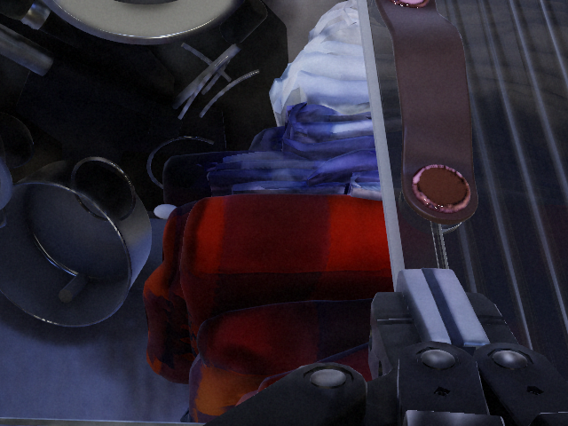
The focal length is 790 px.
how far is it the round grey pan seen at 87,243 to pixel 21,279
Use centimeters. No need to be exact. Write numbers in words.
four centimetres
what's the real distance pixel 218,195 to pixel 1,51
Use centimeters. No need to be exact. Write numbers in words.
twelve centimetres
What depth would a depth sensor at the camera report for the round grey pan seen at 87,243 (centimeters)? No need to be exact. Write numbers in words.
forty-five centimetres
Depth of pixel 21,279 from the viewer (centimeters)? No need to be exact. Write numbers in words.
forty-four centimetres
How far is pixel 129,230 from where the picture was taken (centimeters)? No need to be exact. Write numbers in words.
forty centimetres
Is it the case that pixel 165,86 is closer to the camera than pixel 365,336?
no
